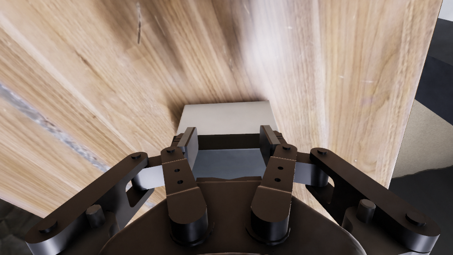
how far is pixel (168, 86) away from the gripper tips Answer: 11.9 cm
For alignment with pixel (154, 200), how should the TCP move sideways and vertically in the tool frame? Answer: Left: 15.3 cm; down: 22.3 cm
Left/right offset of pixel (387, 96) with respect to the end effector? Answer: Right: 20.1 cm
